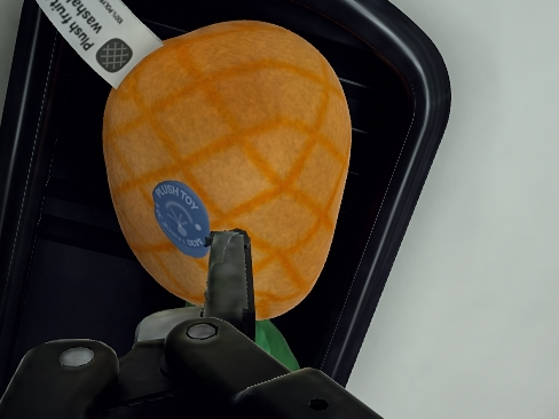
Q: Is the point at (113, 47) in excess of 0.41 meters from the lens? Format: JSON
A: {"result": false}
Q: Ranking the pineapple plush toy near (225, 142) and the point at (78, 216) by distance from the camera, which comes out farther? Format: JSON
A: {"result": "point at (78, 216)"}
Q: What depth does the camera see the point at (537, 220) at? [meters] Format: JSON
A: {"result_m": 0.340}
